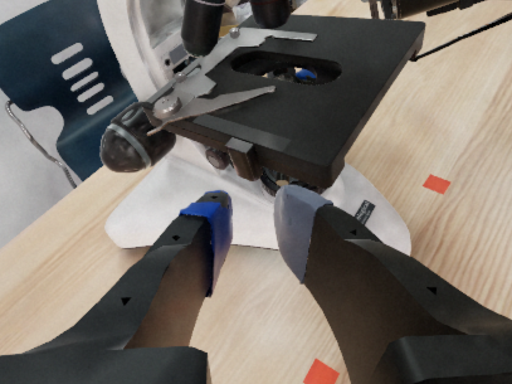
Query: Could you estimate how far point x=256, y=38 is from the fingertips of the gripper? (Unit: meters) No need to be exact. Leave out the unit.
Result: 0.16
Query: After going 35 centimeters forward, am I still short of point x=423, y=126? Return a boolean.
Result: false
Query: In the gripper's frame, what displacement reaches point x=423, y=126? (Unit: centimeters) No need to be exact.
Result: 23 to the right; 9 down; 25 forward
